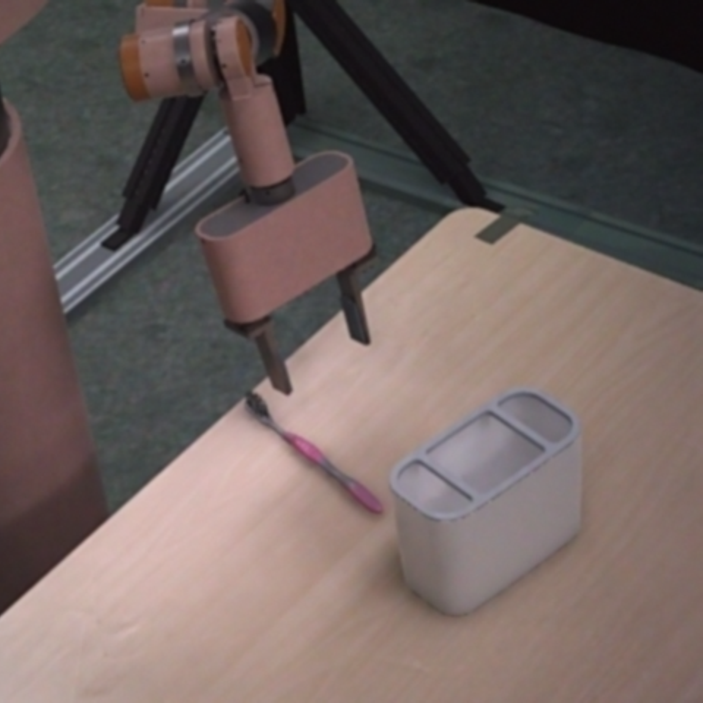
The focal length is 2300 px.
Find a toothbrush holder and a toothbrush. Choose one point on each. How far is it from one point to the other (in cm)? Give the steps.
Toothbrush holder: pixel (510, 445), depth ≈ 183.0 cm
Toothbrush: pixel (378, 508), depth ≈ 186.6 cm
Difference across the image ≈ 11.4 cm
Depth difference = 186.6 - 183.0 = 3.6 cm
Total distance = sqrt(difference across the image^2 + depth difference^2) = sqrt(11.4^2 + 3.6^2) = 12.0 cm
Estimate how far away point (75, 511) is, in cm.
217.1
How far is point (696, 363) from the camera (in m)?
1.948
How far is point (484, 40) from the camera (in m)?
3.402
